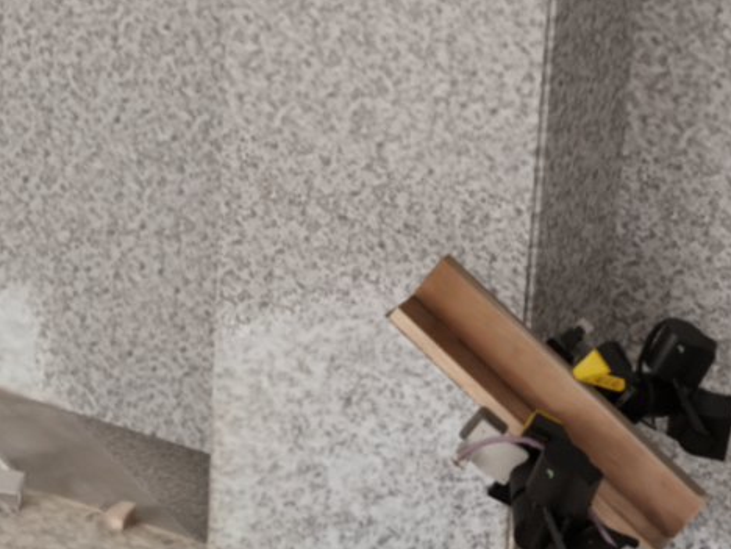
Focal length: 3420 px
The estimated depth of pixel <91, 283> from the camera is 502 cm.
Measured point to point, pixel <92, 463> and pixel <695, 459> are 92 cm apart.
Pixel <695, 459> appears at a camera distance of 461 cm.
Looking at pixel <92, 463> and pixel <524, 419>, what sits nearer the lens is pixel <524, 419>.
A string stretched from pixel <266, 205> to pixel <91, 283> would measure 59 cm.
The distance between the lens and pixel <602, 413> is 400 cm.
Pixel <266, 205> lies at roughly 451 cm from the camera.
